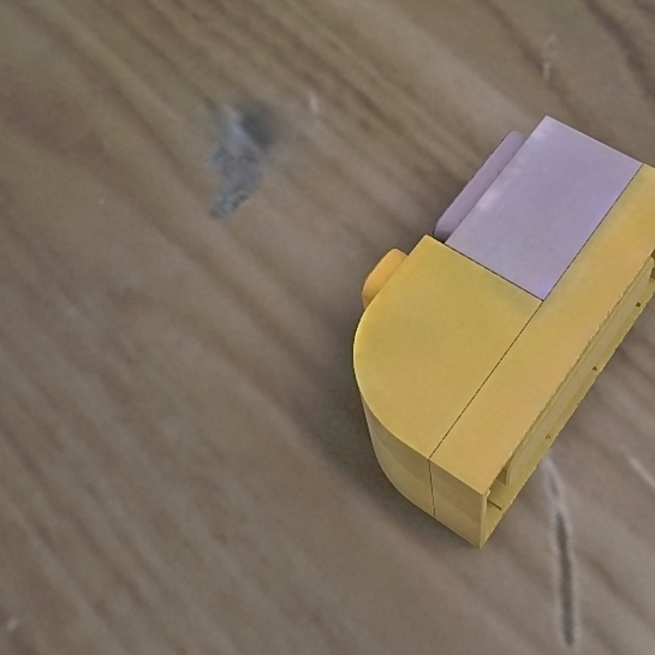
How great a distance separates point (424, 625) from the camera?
0.558 ft

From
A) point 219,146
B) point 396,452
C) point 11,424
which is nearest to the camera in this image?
point 396,452

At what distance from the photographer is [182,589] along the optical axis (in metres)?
0.178

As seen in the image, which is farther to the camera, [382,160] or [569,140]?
[382,160]

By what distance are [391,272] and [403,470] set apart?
0.107 ft

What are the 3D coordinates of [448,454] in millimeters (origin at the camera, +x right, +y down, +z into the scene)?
(18, 19, 149)

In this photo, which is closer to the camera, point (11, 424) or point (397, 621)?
point (397, 621)

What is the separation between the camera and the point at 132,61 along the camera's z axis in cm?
23.5

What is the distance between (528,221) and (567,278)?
12 mm

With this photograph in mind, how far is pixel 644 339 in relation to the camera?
0.188 metres

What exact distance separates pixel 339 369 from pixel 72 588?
6.2 centimetres

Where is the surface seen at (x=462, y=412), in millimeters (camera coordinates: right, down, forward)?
(20, 13, 152)

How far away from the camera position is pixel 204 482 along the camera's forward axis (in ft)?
0.612

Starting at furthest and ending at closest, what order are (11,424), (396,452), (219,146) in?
(219,146) → (11,424) → (396,452)

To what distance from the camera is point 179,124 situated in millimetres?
225

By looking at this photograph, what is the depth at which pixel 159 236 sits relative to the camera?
21.2 centimetres

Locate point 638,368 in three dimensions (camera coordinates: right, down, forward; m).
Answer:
(0.058, 0.008, 0.185)

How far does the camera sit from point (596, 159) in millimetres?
169

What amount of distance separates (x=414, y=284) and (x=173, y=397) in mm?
58

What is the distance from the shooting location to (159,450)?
190mm

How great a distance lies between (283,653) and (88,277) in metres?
0.086

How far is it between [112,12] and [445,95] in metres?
0.085

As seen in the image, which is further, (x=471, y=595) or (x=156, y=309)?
(x=156, y=309)
